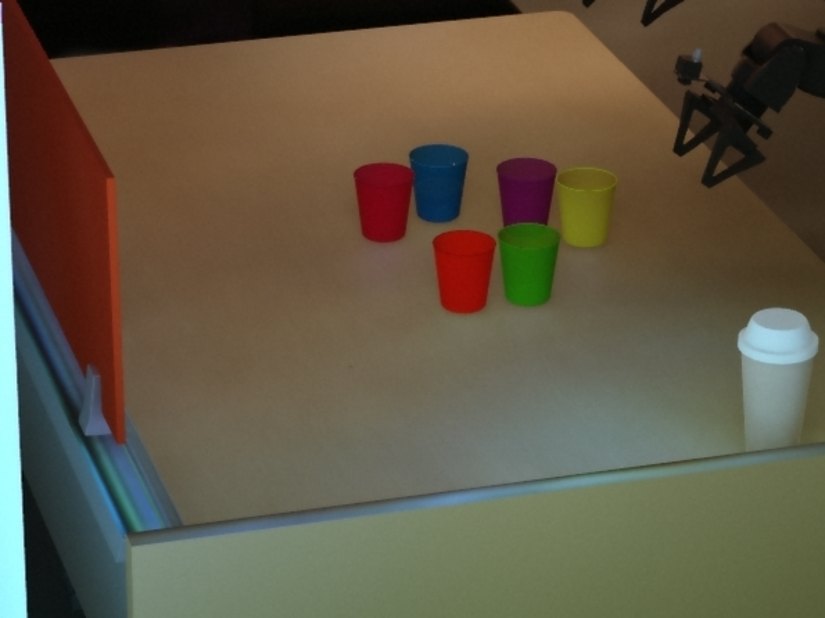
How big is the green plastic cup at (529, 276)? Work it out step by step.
Physical size ≈ 10.5 cm
Edges: (529, 223), (529, 306)
Size in the image = 306 - 223 = 83 px
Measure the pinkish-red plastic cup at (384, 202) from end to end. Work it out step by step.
Physical size ≈ 10.5 cm
Edges: (384, 162), (384, 242)
Size in the image = 242 - 162 = 80 px
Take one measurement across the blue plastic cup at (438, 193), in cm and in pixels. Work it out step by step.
Physical size ≈ 10.5 cm
Edges: (438, 144), (438, 223)
Size in the image = 223 - 144 = 79 px
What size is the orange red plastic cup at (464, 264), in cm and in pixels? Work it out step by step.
Physical size ≈ 10.4 cm
Edges: (464, 230), (464, 312)
Size in the image = 312 - 230 = 82 px
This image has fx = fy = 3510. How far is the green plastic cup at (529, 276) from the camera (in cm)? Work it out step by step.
Depth = focal length * physical size / size in the image = 3510 * 10.5 / 83 = 444.0 cm
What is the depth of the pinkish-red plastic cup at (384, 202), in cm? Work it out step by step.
Depth = focal length * physical size / size in the image = 3510 * 10.5 / 80 = 460.7 cm
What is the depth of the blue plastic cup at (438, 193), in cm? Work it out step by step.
Depth = focal length * physical size / size in the image = 3510 * 10.5 / 79 = 466.5 cm
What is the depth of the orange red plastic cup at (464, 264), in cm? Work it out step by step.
Depth = focal length * physical size / size in the image = 3510 * 10.4 / 82 = 445.2 cm
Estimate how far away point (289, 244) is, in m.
4.385
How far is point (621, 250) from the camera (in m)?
4.393
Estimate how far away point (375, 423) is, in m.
3.941
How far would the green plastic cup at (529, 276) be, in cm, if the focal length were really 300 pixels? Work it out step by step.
Depth = focal length * physical size / size in the image = 300 * 10.5 / 83 = 38.0 cm
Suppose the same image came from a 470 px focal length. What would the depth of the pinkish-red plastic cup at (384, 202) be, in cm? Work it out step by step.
Depth = focal length * physical size / size in the image = 470 * 10.5 / 80 = 61.7 cm
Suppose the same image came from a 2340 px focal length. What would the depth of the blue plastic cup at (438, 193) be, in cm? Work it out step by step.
Depth = focal length * physical size / size in the image = 2340 * 10.5 / 79 = 311.0 cm
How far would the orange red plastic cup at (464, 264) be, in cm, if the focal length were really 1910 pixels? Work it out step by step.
Depth = focal length * physical size / size in the image = 1910 * 10.4 / 82 = 242.2 cm
